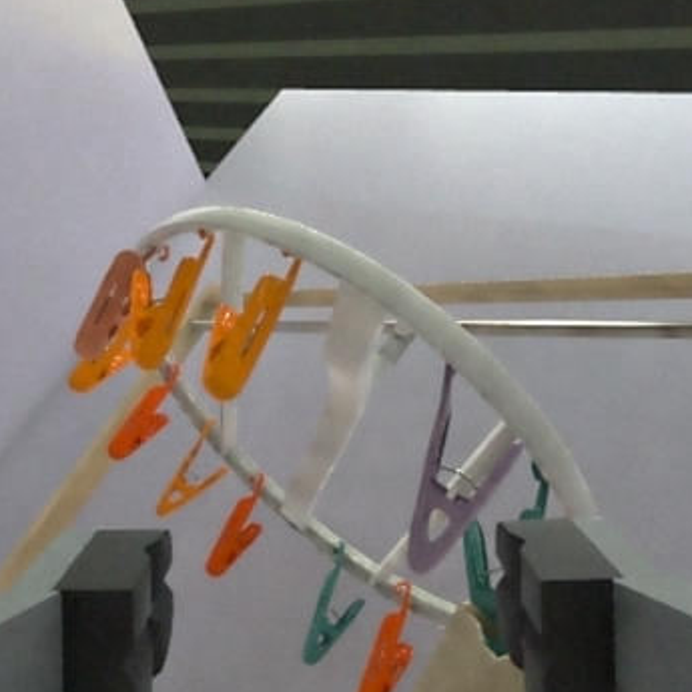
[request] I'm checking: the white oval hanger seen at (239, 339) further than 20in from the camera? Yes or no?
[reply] no
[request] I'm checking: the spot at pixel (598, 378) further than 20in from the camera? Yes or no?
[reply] yes
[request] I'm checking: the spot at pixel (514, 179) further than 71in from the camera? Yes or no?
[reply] no
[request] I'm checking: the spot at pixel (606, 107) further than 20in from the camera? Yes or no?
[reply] yes
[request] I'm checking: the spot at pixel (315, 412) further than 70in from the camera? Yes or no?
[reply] no
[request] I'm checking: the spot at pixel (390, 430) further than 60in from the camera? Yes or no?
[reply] no
